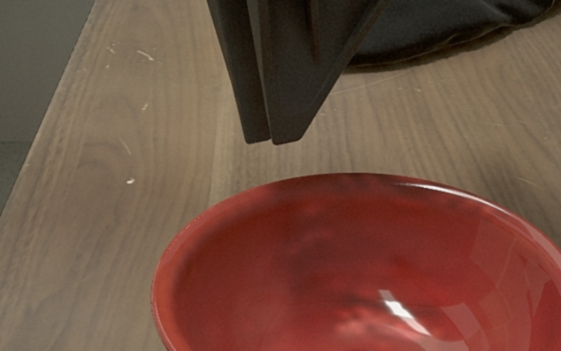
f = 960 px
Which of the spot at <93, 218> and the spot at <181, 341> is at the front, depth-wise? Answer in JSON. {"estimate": "spot at <181, 341>"}
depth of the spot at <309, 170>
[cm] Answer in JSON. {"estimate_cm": 54.6}
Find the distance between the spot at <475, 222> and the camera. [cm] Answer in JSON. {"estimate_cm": 41.1}
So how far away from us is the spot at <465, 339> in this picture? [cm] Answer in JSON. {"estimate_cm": 40.1}
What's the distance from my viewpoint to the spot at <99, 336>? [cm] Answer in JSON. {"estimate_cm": 42.1}
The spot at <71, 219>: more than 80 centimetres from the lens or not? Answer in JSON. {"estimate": false}
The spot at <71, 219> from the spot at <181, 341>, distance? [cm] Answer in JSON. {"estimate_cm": 18.6}
